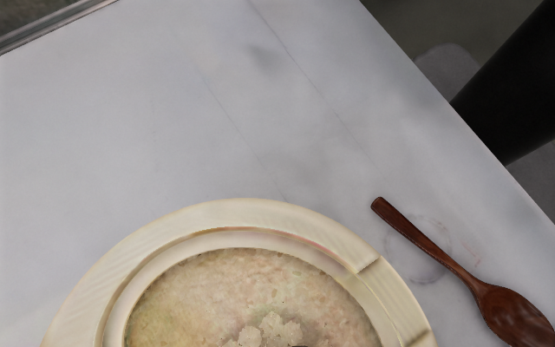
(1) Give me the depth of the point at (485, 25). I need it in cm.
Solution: 126.3 cm
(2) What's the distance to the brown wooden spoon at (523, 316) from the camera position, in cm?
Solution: 32.4 cm
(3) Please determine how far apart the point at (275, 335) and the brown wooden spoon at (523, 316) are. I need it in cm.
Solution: 25.3 cm
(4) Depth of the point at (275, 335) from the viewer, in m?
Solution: 0.191 m
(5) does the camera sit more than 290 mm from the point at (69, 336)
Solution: No
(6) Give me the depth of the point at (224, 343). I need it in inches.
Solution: 7.6 in
